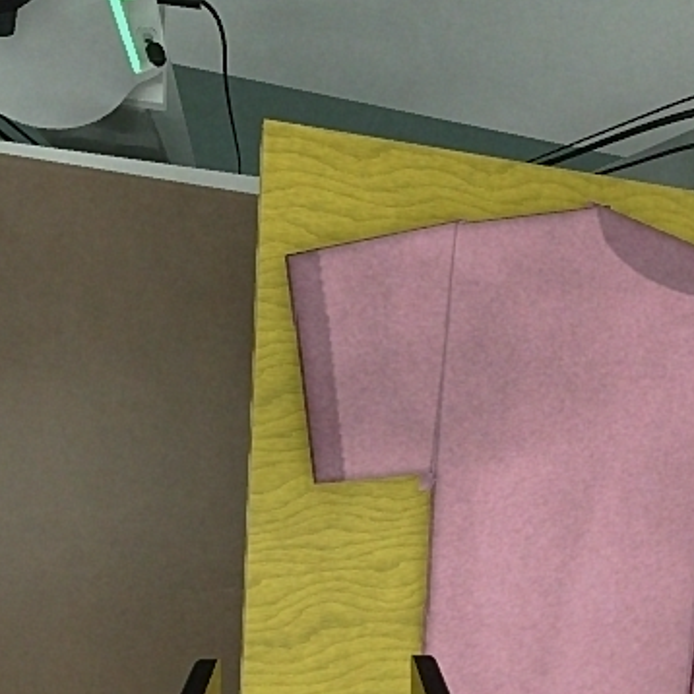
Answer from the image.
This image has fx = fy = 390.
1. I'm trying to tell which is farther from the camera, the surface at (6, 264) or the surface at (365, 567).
Of the surface at (6, 264) and the surface at (365, 567), the camera is farther from the surface at (6, 264).
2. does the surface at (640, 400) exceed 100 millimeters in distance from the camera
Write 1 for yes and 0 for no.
1
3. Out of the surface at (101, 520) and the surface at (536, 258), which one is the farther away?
Of the pair the surface at (101, 520) and the surface at (536, 258), the one farther out is the surface at (101, 520).
